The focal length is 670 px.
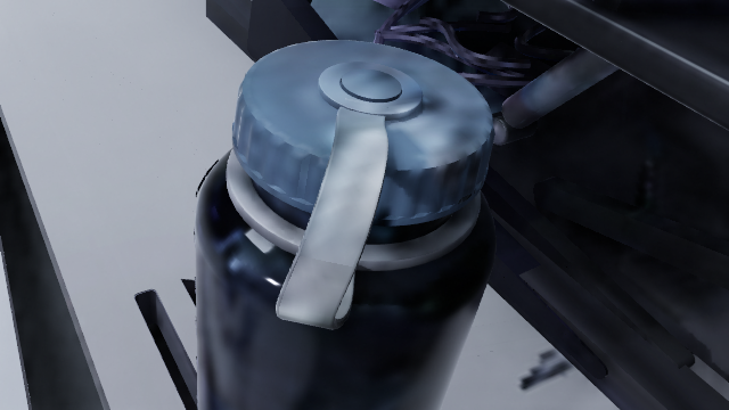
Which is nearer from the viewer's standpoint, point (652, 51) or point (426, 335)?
point (426, 335)

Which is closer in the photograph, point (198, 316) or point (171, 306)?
point (198, 316)

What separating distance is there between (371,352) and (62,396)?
40.0 centimetres

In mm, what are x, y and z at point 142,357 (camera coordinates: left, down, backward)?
(114, 78, -342)

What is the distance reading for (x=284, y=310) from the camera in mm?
132

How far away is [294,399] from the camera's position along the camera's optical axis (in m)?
0.187

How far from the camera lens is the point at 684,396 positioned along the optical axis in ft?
1.124

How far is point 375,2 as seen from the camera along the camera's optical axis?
75.7cm

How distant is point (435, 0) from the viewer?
790 mm

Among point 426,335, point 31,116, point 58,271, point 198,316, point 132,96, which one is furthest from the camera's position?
point 132,96

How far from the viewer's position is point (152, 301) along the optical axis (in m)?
0.384

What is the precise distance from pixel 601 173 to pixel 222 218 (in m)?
0.303

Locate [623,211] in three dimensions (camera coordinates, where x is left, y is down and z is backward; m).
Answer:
(-0.149, 0.004, -0.382)

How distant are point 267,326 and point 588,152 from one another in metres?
0.306

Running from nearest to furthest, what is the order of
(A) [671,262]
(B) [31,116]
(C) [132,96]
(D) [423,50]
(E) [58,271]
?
1. (A) [671,262]
2. (E) [58,271]
3. (B) [31,116]
4. (C) [132,96]
5. (D) [423,50]

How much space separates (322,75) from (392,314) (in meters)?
0.065

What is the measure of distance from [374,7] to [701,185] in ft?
1.537

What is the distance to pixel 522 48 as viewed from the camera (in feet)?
1.863

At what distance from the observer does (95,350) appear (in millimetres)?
341

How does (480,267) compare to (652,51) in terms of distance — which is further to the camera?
(652,51)

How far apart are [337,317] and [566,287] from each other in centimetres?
28.5

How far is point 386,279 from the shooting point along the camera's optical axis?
0.168 m

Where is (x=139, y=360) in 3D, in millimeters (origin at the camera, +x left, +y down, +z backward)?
(115, 79, -340)
